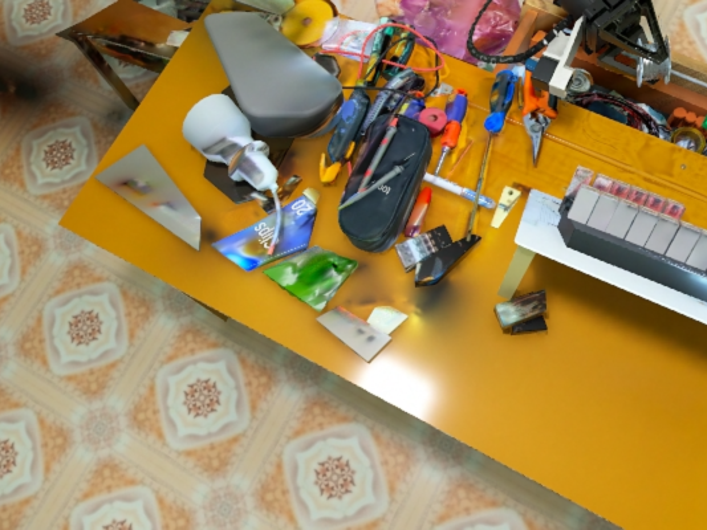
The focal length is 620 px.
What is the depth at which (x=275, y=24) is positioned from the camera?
1026 millimetres

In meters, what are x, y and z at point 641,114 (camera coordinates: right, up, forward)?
(0.480, 0.251, 1.036)

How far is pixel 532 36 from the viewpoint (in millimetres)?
1107

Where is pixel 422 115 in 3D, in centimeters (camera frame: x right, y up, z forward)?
(10.3, 22.2, 92.8)

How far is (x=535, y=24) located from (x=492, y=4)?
457 millimetres

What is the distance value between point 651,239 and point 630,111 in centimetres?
45.5

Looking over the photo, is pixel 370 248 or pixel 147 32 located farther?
pixel 147 32

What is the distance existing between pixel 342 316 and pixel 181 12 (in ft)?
4.87

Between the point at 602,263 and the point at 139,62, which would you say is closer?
the point at 602,263

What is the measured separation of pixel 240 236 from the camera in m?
0.92

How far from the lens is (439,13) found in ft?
4.84

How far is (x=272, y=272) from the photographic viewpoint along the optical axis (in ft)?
2.94

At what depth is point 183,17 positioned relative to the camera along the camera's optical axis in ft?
6.32

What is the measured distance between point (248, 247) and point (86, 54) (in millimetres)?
1078

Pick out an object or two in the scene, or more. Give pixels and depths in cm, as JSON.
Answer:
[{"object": "grey sheet", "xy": [167, 208], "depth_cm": 95.2}, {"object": "dark grey container", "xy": [287, 107], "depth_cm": 90.1}, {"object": "black tool pouch", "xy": [393, 202], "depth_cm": 85.5}, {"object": "white relay panel", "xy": [643, 253], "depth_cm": 66.1}, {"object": "white lamp", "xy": [232, 134], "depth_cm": 89.4}]

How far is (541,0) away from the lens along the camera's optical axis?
1043mm

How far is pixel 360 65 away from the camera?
3.192 feet

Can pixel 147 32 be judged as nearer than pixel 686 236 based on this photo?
No
